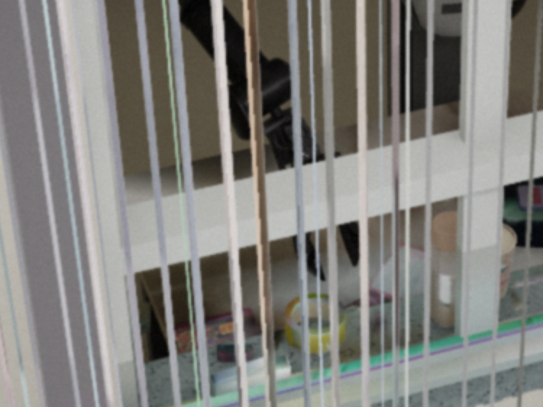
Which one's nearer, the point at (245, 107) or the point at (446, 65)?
Between the point at (245, 107) and the point at (446, 65), the one that comes first in depth is the point at (245, 107).
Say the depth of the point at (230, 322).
In camera coordinates, the point at (230, 322) has a depth of 3.66 metres.
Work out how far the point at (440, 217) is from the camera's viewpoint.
The depth of the point at (440, 217) is 3.29 metres.
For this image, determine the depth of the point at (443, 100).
The distance from the camera to the point at (443, 100) comes out to 4.21 metres.
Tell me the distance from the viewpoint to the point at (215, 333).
From the viewpoint of this photo, the point at (215, 333) is 3.64 metres away.
